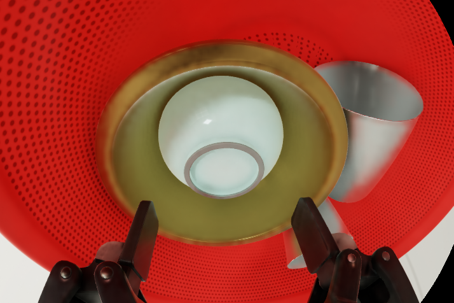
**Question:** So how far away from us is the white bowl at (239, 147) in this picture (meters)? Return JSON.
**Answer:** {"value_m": 0.124}

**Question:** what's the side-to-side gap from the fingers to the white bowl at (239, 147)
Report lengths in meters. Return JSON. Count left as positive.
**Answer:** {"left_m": -0.011}

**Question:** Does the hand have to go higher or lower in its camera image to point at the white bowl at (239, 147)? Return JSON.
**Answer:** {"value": "up"}

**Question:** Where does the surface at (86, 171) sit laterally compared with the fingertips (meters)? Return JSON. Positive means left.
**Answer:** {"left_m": 0.103}

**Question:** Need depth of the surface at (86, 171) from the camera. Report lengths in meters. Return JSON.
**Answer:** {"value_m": 0.115}

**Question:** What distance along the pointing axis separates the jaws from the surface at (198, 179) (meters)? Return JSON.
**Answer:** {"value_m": 0.049}

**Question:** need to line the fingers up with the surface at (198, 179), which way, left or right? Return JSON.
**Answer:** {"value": "left"}

